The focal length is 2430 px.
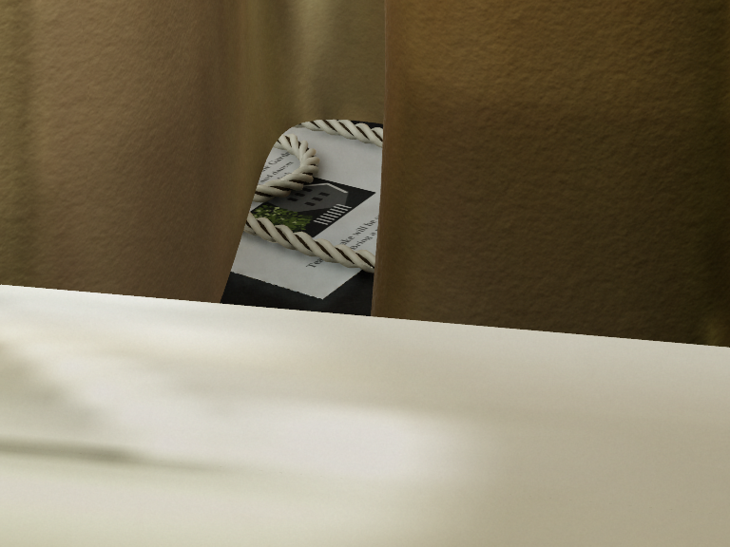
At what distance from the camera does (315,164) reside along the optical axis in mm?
1379

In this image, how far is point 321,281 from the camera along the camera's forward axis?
1267mm

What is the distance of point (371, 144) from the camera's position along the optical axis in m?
1.416

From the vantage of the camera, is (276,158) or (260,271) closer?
(260,271)

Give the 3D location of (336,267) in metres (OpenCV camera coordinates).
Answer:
(-0.015, -0.003, 1.281)

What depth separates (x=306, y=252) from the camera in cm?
129.1

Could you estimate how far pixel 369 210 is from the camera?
134.1 centimetres

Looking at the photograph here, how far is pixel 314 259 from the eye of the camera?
1.289 meters

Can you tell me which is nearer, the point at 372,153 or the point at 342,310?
the point at 342,310

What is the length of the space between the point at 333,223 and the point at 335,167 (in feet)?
0.232

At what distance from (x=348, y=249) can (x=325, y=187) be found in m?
0.095

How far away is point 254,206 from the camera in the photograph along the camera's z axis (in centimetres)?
134.4

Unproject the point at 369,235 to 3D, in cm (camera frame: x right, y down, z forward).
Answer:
(0.2, -2.0, 131.4)

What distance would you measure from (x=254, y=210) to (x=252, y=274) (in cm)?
7.5

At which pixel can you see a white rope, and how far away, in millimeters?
[298, 240], 1293 millimeters

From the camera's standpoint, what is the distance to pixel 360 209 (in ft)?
4.402

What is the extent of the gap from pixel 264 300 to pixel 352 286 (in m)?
0.048
